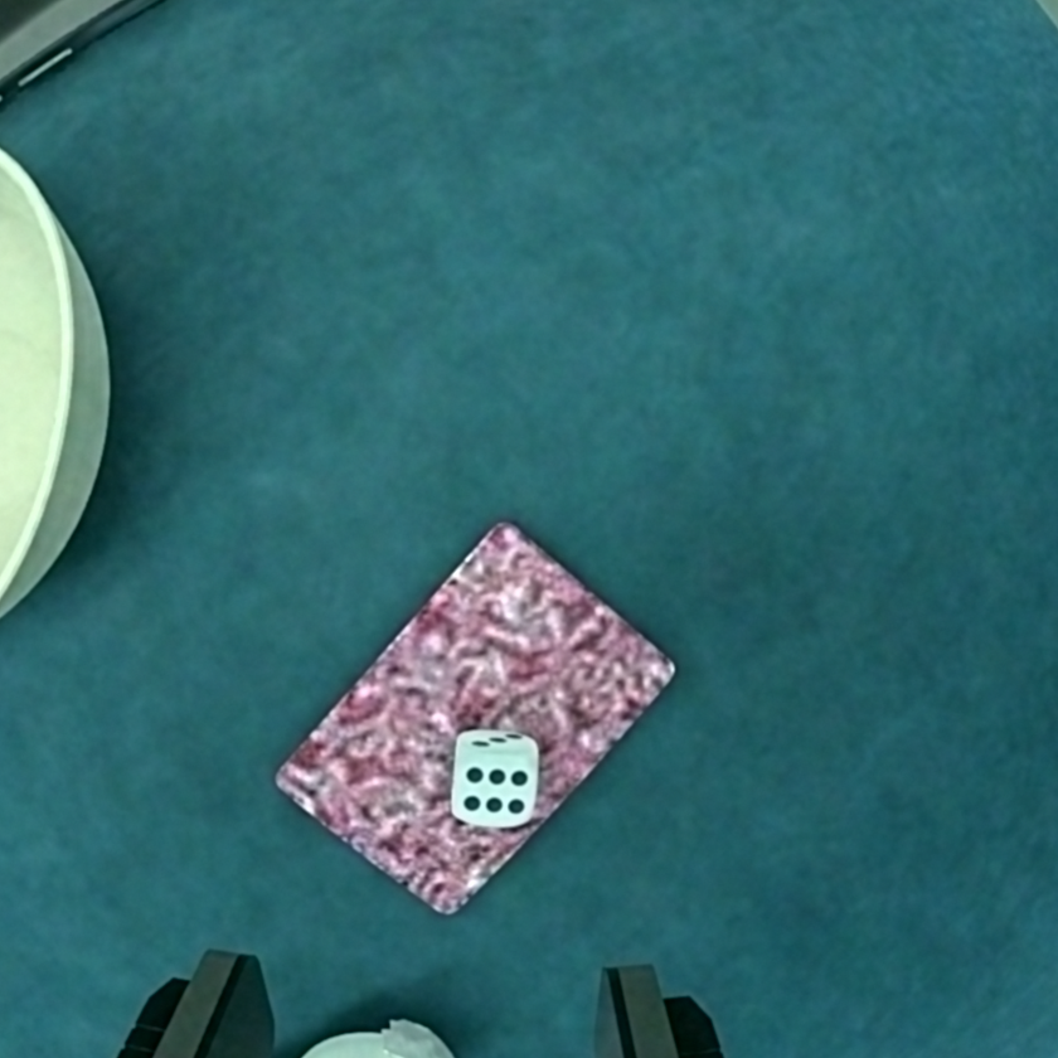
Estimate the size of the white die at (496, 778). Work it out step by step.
Real span ≈ 1.8 cm
Endpoints: (453, 775), (537, 781)
Apparent span = √((537 - 453)² + (781 - 775)²) = 84 px
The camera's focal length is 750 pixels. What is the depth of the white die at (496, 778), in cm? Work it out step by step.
Depth = focal length × real span / apparent span = 750 × 1.8 / 84 = 16.1 cm
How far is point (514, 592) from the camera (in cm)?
16.8
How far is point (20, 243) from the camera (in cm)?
14.7
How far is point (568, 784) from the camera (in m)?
0.168
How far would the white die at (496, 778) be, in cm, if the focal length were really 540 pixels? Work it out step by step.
Depth = focal length × real span / apparent span = 540 × 1.8 / 84 = 11.6 cm
